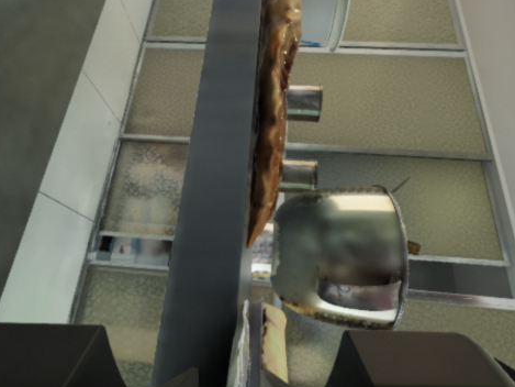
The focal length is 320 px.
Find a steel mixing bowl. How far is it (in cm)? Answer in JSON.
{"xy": [310, 241], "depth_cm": 42.5}
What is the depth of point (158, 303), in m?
1.52
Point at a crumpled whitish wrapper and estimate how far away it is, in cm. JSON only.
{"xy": [234, 382], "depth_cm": 12.6}
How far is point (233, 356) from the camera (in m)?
0.14
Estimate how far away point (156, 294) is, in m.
1.54
